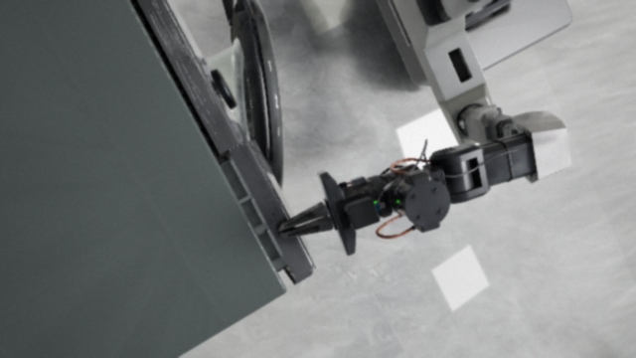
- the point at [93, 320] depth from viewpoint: 510 millimetres
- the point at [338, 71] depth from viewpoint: 1461 millimetres
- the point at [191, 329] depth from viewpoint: 540 millimetres
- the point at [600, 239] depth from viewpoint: 1780 millimetres
